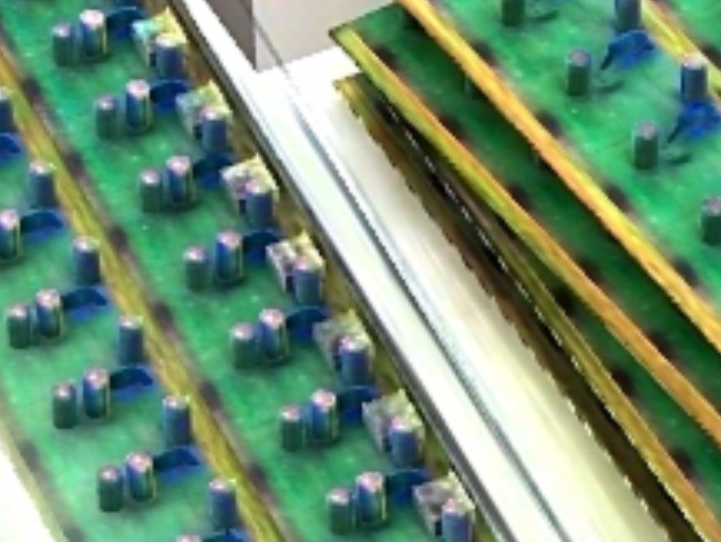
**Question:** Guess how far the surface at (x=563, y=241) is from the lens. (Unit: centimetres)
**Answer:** ~143 cm

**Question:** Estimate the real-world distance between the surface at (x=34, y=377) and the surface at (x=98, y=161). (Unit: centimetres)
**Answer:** ~8 cm

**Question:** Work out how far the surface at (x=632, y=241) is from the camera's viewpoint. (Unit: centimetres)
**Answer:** ~141 cm

